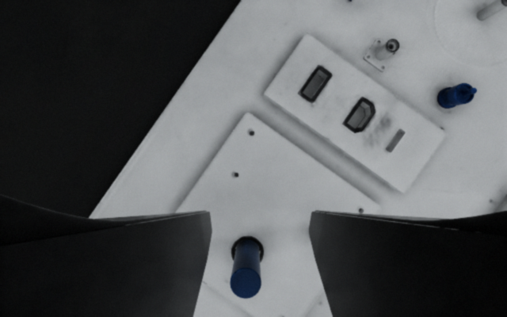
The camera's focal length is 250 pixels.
the surface at (x=219, y=108) horizontal side vs hand	left
fingertips to the surface at (x=173, y=210)	3.8 inches
fingertips to the surface at (x=219, y=108) along approach axis	3.7 inches
the surface at (x=217, y=277) offset left or right of the fingertips	left 1.1 inches
